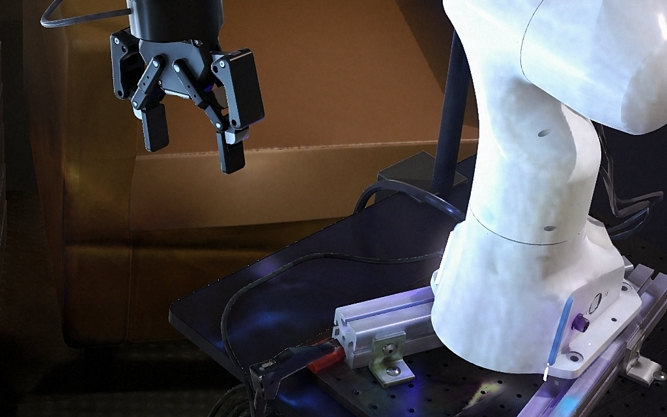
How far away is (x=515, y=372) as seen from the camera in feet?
5.119

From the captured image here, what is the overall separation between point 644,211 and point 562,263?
237 mm

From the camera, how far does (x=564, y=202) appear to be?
1470 mm

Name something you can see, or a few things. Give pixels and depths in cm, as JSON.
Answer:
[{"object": "dark grey cable", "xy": [264, 278], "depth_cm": 172.3}]

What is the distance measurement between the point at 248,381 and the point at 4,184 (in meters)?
1.124

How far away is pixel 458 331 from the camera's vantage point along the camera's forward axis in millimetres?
1570

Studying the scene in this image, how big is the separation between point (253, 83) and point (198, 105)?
5.0cm

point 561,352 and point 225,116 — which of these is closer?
point 225,116

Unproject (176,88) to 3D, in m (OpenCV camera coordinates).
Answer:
(-0.127, -0.097, 1.329)

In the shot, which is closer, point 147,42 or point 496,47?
point 147,42

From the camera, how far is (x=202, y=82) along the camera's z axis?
4.292 ft

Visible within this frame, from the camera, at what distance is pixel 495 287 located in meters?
1.527

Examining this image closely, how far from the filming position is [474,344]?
1560mm

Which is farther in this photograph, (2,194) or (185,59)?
(2,194)

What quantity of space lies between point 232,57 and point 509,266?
0.376m

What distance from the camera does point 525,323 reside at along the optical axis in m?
1.538

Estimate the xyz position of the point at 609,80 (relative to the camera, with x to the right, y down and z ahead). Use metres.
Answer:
(0.224, -0.104, 1.339)

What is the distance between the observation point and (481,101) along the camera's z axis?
145.8 centimetres
